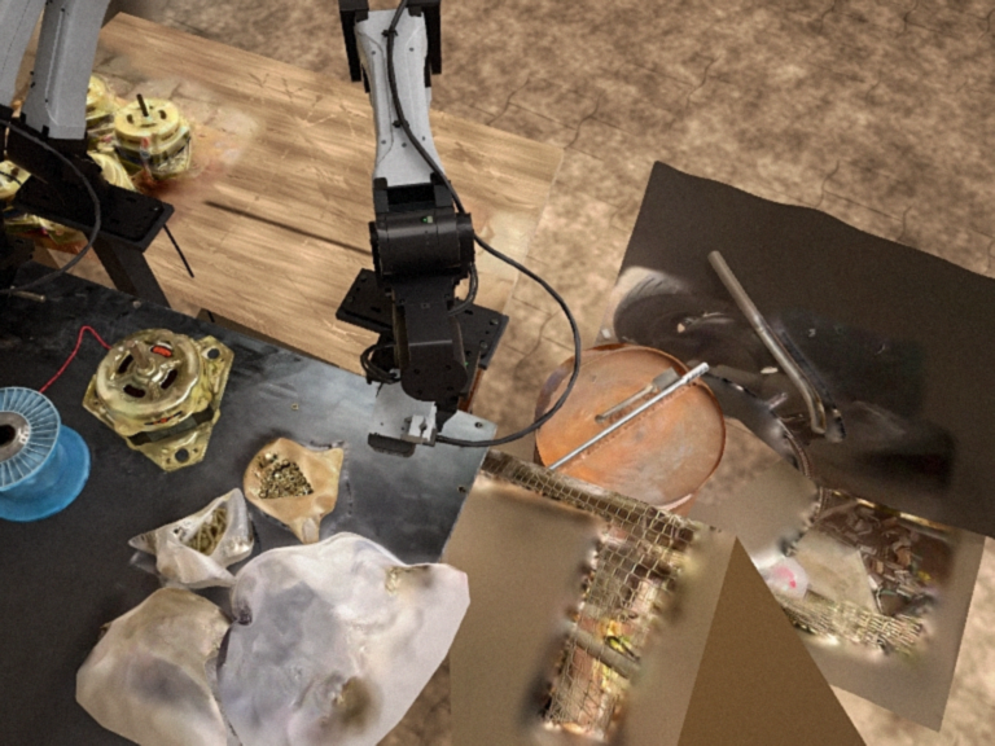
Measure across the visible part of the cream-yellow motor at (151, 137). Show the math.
Real size ≈ 14.8 cm
Opposite edges: (114, 131), (203, 147)
Size in the image = √((203 − 114)² + (147 − 131)²) = 90 px
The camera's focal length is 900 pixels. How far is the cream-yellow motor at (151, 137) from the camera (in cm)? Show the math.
Depth = focal length × real size / size in the image = 900 × 14.8 / 90 = 148.0 cm
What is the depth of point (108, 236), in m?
1.224
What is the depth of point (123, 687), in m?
0.887
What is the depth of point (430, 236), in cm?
74.2
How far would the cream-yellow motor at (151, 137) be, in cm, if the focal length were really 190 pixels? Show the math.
Depth = focal length × real size / size in the image = 190 × 14.8 / 90 = 31.2 cm
